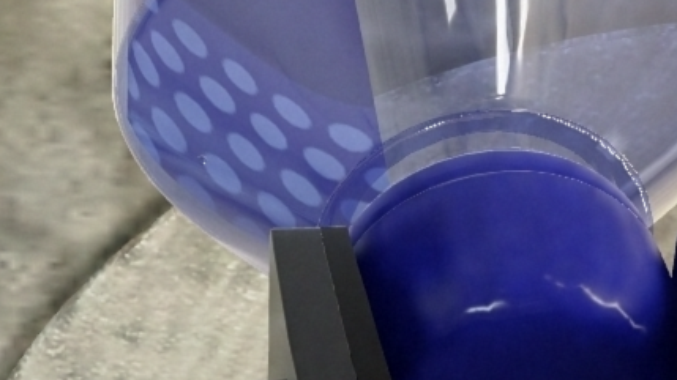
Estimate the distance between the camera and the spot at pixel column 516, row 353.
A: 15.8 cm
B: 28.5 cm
A
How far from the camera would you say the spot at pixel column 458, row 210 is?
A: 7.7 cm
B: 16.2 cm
B
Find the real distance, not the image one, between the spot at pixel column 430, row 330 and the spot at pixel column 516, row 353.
0.8 cm
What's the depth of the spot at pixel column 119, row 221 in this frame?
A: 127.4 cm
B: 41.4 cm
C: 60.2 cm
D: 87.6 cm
B
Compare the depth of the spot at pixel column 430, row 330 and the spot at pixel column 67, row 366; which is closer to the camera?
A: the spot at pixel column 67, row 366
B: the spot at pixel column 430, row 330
B
